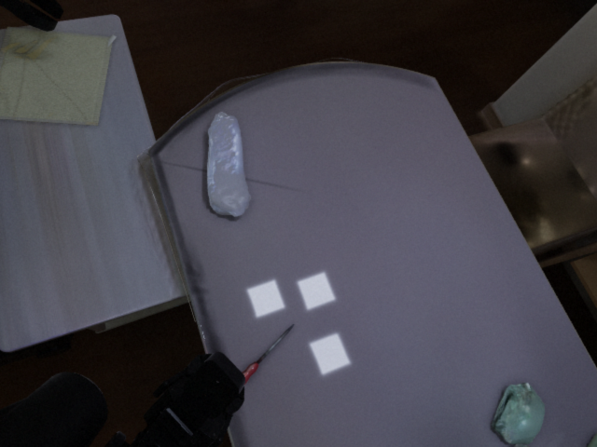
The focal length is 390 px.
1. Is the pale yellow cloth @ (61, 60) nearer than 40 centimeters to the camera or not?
No.
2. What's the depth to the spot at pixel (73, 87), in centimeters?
89.6
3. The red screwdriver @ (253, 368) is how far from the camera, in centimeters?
67.0
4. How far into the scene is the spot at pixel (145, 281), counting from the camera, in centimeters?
78.1
